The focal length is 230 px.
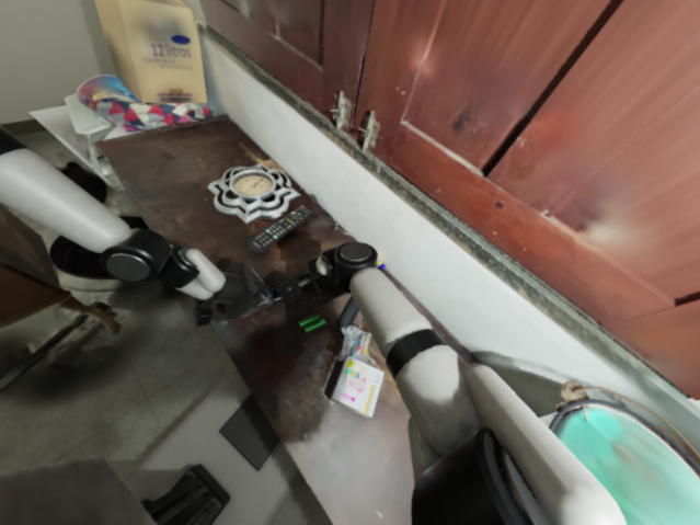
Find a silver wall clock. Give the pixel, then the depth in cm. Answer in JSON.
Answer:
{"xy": [250, 186], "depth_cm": 72.7}

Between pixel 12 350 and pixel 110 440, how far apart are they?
2.057ft

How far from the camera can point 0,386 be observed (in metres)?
0.91

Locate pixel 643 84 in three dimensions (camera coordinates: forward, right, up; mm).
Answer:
(220, 277, 168)

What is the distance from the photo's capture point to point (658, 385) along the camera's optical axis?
324mm

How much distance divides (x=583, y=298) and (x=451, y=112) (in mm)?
342

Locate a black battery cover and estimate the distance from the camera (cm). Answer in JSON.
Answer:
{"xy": [347, 315], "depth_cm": 56.3}

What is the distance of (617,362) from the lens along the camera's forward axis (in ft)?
1.15

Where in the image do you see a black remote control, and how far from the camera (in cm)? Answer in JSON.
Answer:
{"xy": [284, 229], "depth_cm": 64.9}

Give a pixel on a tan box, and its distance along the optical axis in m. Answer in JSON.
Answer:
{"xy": [149, 27], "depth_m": 0.716}

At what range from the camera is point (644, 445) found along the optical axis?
0.30m

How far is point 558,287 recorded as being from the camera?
0.36m

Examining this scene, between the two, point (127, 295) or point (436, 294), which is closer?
point (436, 294)

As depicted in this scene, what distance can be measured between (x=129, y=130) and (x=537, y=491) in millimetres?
1234

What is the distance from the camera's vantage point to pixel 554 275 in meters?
0.36

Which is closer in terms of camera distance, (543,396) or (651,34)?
(651,34)

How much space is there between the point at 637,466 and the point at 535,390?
0.22 meters

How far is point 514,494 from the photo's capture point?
0.370 ft

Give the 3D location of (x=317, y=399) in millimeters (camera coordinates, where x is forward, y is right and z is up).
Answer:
(469, -67, -276)

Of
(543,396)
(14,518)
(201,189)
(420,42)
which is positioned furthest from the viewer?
(201,189)

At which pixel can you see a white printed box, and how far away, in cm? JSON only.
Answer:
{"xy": [356, 373], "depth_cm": 46.8}

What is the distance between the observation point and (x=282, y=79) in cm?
59.2
